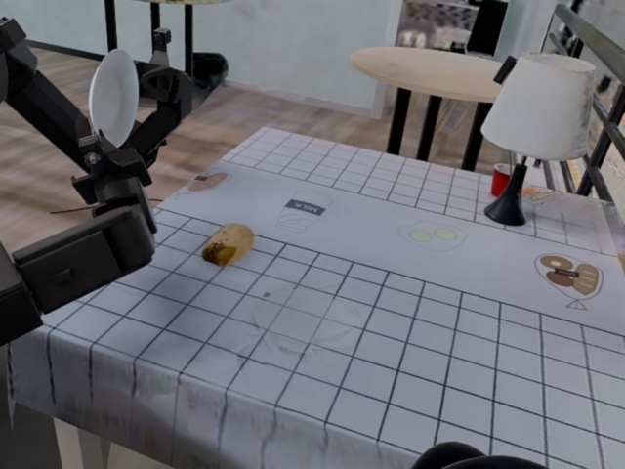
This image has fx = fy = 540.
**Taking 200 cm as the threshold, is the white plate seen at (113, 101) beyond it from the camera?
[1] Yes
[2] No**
2

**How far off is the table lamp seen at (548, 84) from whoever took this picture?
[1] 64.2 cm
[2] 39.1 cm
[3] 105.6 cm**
3

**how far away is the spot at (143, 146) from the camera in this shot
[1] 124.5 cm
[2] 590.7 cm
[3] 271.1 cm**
1

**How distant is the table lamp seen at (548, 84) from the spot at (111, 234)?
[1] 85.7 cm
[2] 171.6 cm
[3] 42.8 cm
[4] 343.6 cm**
1

